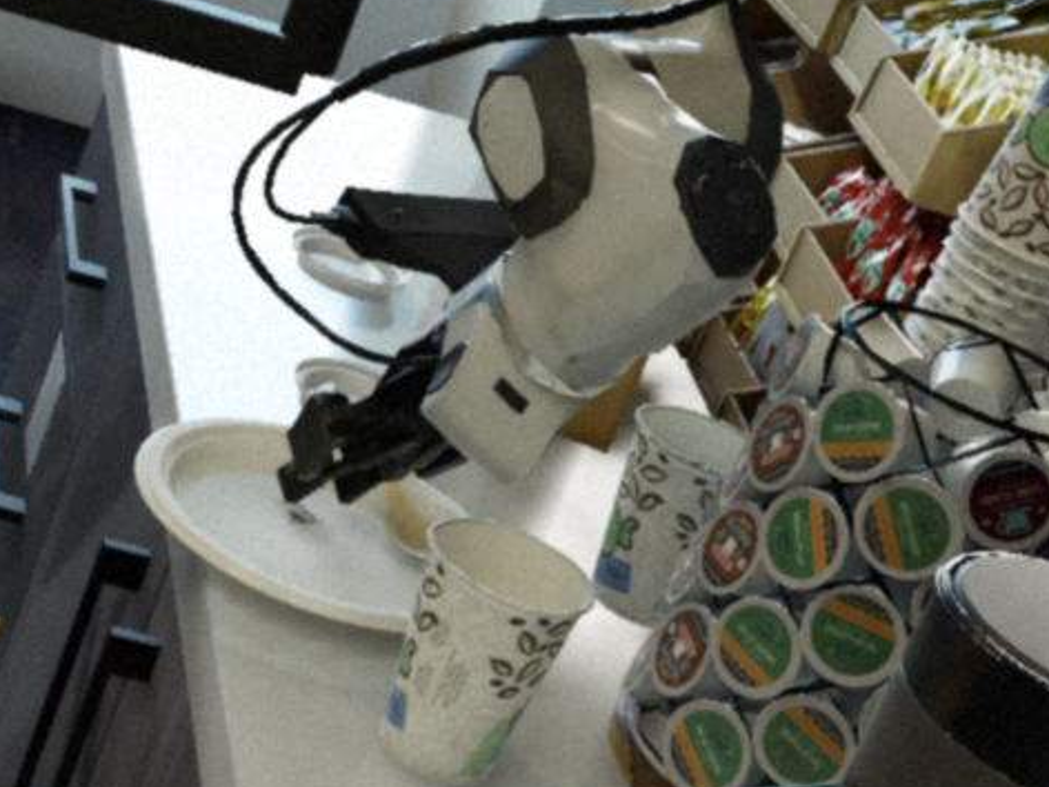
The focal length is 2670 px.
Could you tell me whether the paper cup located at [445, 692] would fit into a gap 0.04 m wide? no
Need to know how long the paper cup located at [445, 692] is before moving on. ~0.13 m
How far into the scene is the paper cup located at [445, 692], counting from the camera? ~1.33 m
